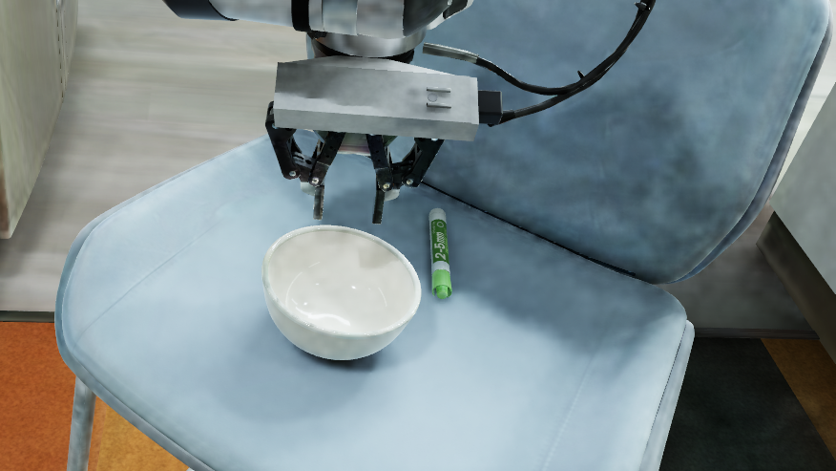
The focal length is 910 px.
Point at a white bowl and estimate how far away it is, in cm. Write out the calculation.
Location: (369, 293)
Opposite edges: (264, 292), (420, 292)
Size in pixels = 420 - 264 = 156 px
Actual size ≈ 12.8 cm
Depth = focal length · actual size / size in pixels = 910 · 12.8 / 156 = 74.7 cm
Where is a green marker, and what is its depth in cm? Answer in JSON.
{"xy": [437, 235], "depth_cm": 88.0}
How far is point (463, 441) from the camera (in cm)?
69.4
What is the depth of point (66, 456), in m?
1.336
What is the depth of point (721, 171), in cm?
80.5
